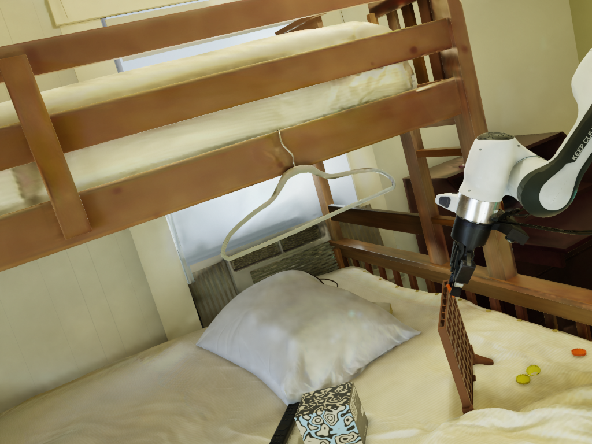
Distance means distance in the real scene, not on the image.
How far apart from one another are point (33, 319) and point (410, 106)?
158.6cm

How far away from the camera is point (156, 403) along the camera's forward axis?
5.428ft

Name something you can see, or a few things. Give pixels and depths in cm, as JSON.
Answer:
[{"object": "white pillow", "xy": [282, 314], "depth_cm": 166.3}, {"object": "white clothes hanger", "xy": [296, 169], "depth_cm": 128.7}]

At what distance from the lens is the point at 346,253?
2.457 m

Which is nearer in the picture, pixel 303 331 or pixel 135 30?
pixel 135 30

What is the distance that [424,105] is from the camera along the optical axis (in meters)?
1.456

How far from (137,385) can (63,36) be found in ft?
3.854

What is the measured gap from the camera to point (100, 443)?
59.83 inches

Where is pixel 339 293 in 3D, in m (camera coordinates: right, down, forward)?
(0.135, 0.223, 1.748)

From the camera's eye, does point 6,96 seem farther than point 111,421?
Yes

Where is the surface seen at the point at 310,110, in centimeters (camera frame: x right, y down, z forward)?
(3.5, -26.4, 132.9)

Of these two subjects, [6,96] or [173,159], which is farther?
[6,96]

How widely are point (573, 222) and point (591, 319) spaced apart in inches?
39.36

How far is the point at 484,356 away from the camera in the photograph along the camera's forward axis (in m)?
1.427

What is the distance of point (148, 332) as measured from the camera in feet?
7.514

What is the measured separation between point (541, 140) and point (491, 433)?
6.543ft

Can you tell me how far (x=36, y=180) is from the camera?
3.593 ft

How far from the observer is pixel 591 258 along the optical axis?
270.4cm
